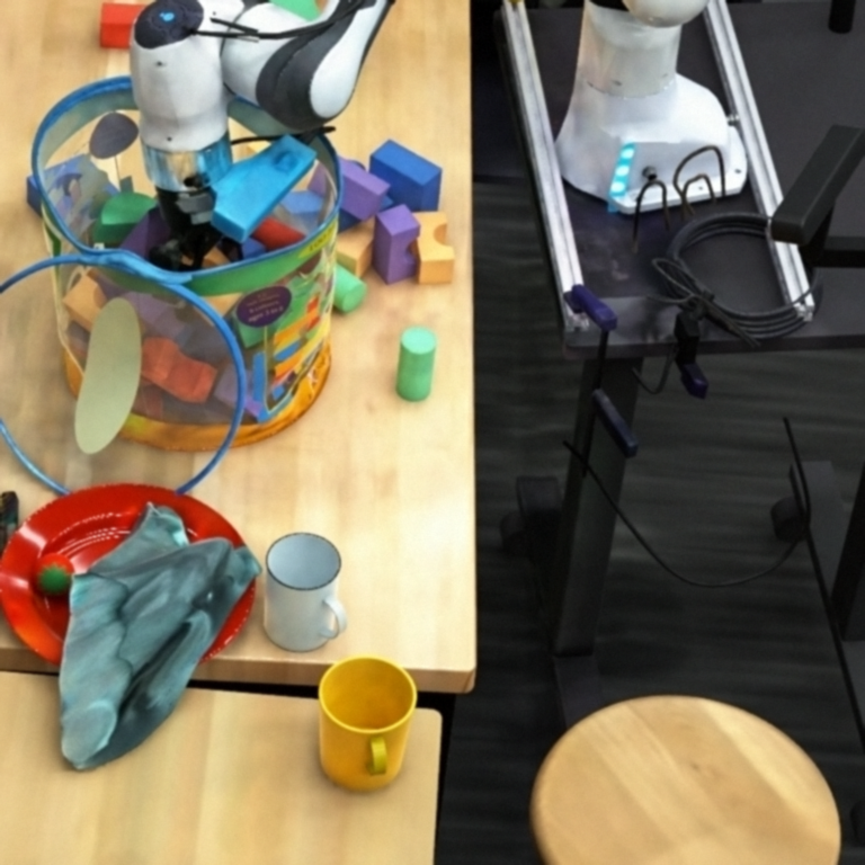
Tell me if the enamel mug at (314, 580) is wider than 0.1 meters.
No
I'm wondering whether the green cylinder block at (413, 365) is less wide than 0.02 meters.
No
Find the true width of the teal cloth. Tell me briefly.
Close to 0.14 meters.
